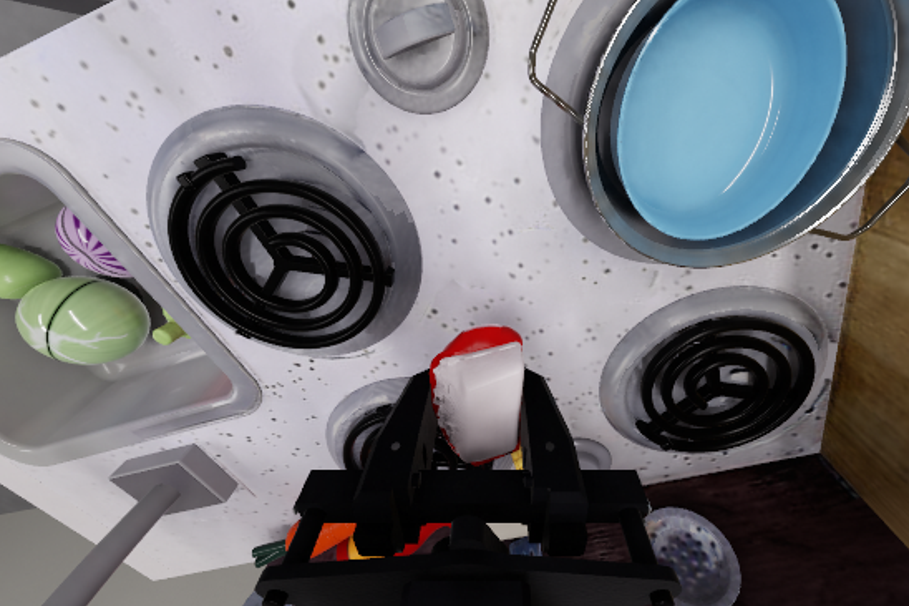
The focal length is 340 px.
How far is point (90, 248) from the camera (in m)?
0.203
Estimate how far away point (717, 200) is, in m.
0.145
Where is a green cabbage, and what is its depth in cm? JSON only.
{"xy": [95, 316], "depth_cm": 23.7}
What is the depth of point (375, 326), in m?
0.194
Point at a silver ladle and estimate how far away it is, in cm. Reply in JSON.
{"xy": [712, 557], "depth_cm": 21.7}
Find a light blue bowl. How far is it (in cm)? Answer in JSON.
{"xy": [719, 118], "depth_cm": 13.2}
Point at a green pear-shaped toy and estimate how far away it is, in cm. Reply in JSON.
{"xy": [5, 266], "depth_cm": 23.7}
